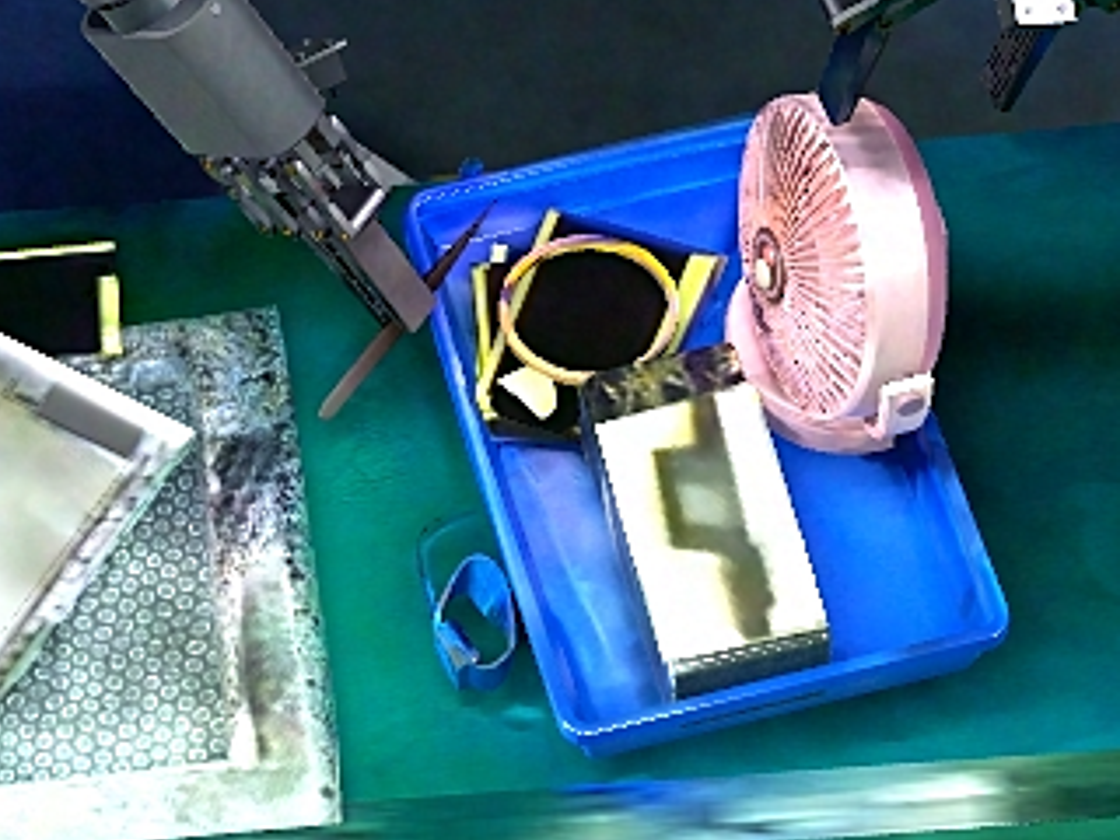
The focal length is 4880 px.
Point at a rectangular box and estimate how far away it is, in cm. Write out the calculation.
Position in the image: (698, 463)
Edge pixels: (630, 549), (790, 503)
Span in the image = sqrt((790 - 630)**2 + (549 - 503)**2) = 166 px
Real span ~ 7.6 cm
Distance from the camera = focal length * real span / span in the image = 4880 * 7.6 / 166 = 223.4 cm
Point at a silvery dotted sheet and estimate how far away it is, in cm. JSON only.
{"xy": [187, 617], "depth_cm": 228.3}
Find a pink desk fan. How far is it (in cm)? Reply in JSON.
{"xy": [862, 341], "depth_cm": 219.1}
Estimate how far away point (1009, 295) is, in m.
2.348
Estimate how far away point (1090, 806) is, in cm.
220.0
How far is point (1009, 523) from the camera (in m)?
2.282
